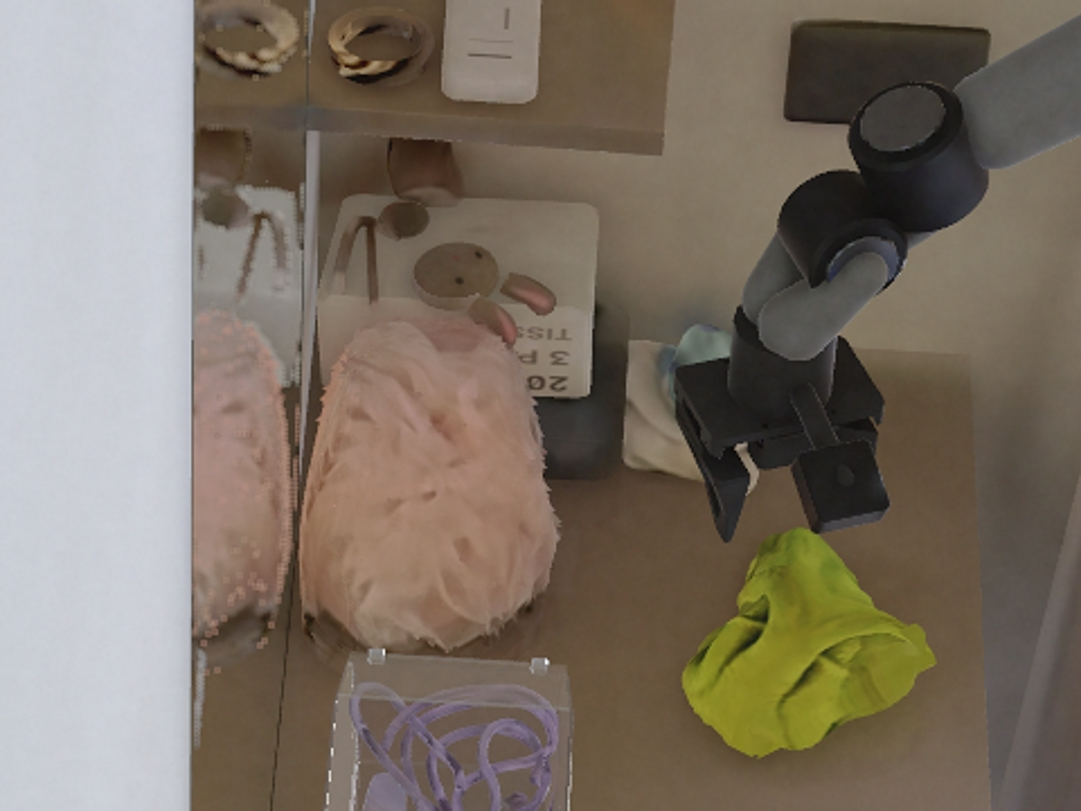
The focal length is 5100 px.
How much is the width of the broad bangle at [401, 68]?
a. 0.03 m b. 0.02 m c. 0.06 m

c. 0.06 m

Between the broad bangle at [401, 68] and the purple coiled cord at [438, 749], how far is it?
a. 0.38 m b. 0.20 m c. 0.72 m

a. 0.38 m

the depth at the green cloth at [802, 593]?
a. 2.93 m b. 1.94 m

a. 2.93 m

